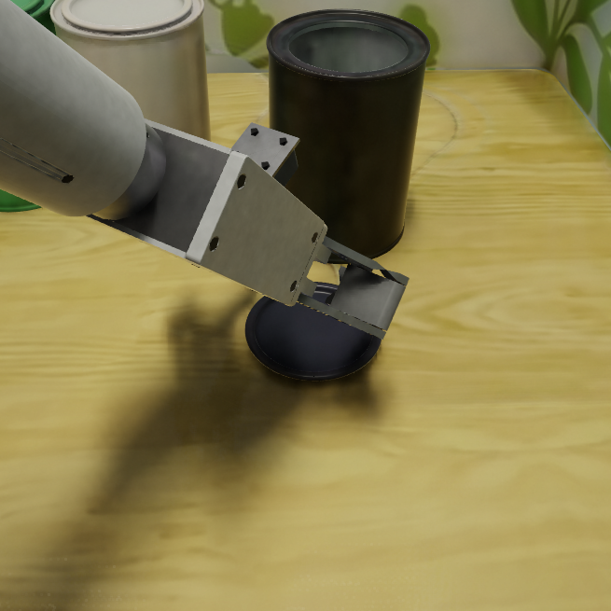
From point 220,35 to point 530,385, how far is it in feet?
1.48

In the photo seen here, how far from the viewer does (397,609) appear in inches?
13.58

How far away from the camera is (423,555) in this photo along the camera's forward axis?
0.36 m

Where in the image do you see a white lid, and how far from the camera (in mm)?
(164, 6), 505 mm

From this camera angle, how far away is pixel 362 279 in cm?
37.0

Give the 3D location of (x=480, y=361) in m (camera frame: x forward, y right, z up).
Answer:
(0.460, 0.108, -0.034)

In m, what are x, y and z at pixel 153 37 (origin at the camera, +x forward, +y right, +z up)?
(0.470, -0.097, 0.170)

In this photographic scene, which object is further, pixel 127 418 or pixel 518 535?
pixel 127 418

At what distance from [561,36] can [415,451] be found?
0.47 meters

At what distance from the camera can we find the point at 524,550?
369 mm

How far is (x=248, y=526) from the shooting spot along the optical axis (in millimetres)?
373

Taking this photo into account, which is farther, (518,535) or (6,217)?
(6,217)

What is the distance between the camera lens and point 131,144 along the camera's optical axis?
228mm

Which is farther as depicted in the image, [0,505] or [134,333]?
[134,333]

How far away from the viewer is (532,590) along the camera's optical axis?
35.4cm

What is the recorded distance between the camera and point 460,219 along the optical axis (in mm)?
567

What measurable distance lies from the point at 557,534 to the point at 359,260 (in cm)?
17.0

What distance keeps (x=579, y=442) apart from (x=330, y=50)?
1.006 ft
